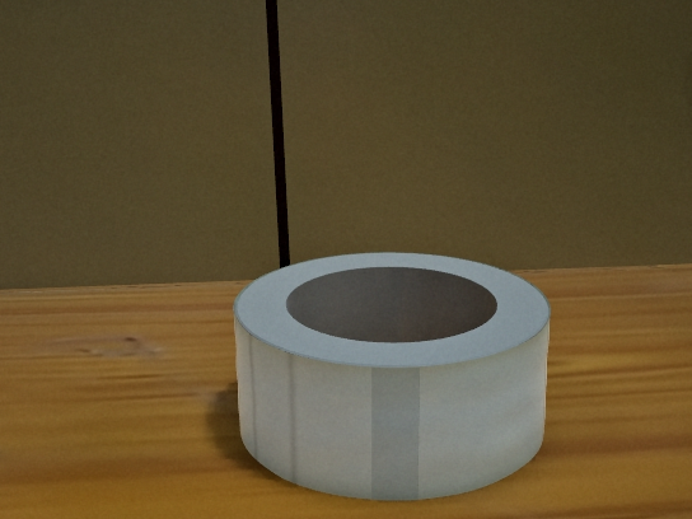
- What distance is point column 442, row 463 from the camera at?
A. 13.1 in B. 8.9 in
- A.
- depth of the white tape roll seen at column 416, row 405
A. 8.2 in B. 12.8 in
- B.
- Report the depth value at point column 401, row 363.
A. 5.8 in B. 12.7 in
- B.
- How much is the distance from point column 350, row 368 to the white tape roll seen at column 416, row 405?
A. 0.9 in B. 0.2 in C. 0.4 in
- A.
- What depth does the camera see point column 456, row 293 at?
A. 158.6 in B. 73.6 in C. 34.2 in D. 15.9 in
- D.
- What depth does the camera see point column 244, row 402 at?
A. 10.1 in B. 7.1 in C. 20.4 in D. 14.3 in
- D.
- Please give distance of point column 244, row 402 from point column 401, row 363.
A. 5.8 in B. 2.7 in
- B.
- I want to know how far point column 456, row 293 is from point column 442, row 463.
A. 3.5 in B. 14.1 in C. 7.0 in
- A.
